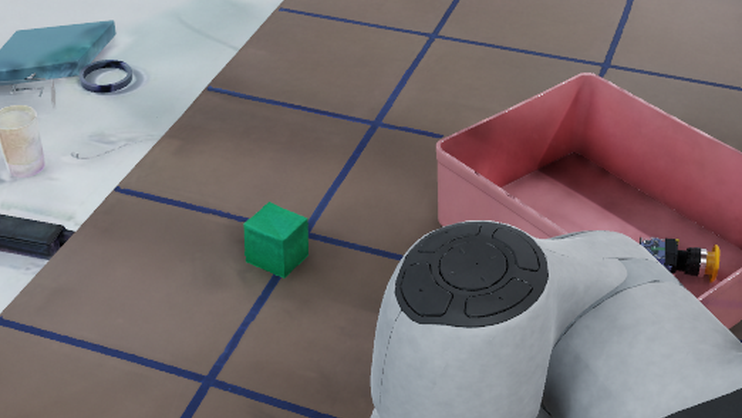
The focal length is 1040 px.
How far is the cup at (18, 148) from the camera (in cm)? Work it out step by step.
True size ≈ 9.6 cm
Opposite edges: (11, 105), (24, 177)
Apparent size = √((24 − 11)² + (177 − 105)²) = 73 px
Depth = focal length × true size ÷ apparent size = 1040 × 9.6 ÷ 73 = 136.8 cm
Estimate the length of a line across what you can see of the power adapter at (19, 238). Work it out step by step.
True size ≈ 4.8 cm
Opposite edges: (17, 254), (23, 217)
Apparent size = √((23 − 17)² + (254 − 217)²) = 37 px
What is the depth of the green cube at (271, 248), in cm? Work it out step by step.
True size ≈ 6.7 cm
Opposite edges: (263, 269), (288, 210)
Apparent size = √((288 − 263)² + (269 − 210)²) = 64 px
Depth = focal length × true size ÷ apparent size = 1040 × 6.7 ÷ 64 = 108.9 cm
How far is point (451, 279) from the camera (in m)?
0.480
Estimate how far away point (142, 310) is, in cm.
105.7
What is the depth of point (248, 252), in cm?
109.7
